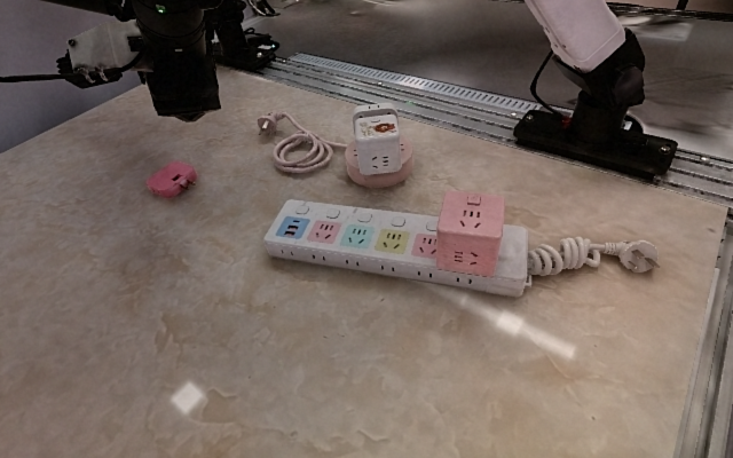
> To pick up the white cube socket adapter seen at (371, 137), how wide is it across? I need it in mm.
56 millimetres
> Estimate the light pink cube socket adapter seen at (473, 221)'s real width, not how big it looks in the image. I need it in mm.
59 millimetres
> How wide must the gripper open to fit around the bright pink plug adapter seen at (165, 181)? I need it in mm.
72 millimetres
> Could you figure out which of the light pink cube socket adapter seen at (473, 221) and the pink round power strip cord is farther away?
the pink round power strip cord
